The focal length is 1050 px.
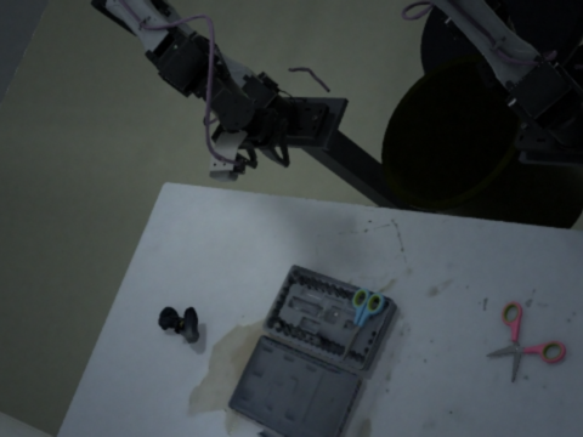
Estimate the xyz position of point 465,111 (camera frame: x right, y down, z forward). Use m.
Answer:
(0.331, -0.204, 1.999)

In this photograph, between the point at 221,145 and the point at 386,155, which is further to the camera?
the point at 386,155

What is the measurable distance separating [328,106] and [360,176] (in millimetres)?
231

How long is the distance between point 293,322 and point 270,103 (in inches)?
16.35

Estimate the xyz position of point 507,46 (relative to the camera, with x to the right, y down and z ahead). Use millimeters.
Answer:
(295, -235, 1441)

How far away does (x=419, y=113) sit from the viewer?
1.97 meters

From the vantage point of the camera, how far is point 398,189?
1.87m

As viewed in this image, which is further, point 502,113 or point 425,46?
point 425,46

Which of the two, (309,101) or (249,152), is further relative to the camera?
(309,101)

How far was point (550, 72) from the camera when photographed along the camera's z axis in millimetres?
1450

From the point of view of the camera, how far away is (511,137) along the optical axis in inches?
81.22

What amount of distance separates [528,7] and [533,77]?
757mm

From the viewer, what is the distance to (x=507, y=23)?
1658mm

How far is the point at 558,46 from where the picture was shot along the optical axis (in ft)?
6.79

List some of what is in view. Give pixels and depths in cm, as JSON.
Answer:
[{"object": "pink scissors", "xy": [518, 350], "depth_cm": 150.8}, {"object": "grey case", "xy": [272, 385], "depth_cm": 176.9}, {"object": "blue scissors", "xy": [361, 317], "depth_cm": 168.3}]

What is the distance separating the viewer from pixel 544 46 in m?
2.09

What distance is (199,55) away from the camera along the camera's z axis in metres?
1.57

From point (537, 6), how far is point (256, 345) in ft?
3.01
